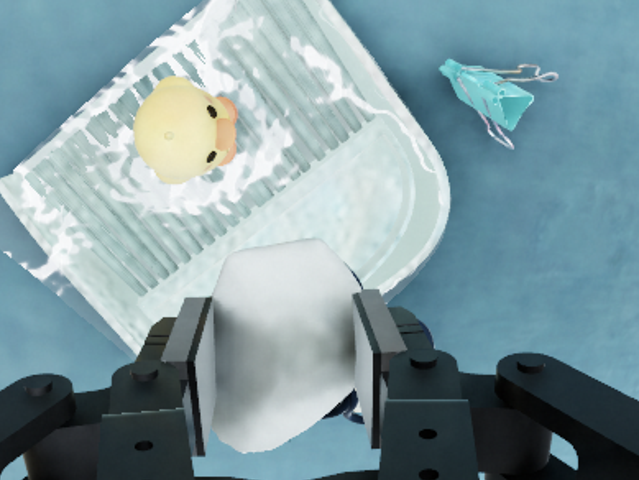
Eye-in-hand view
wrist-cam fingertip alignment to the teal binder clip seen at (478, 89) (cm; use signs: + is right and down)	[7, -5]
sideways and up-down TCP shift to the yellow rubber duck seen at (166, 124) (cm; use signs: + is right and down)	[-4, -4]
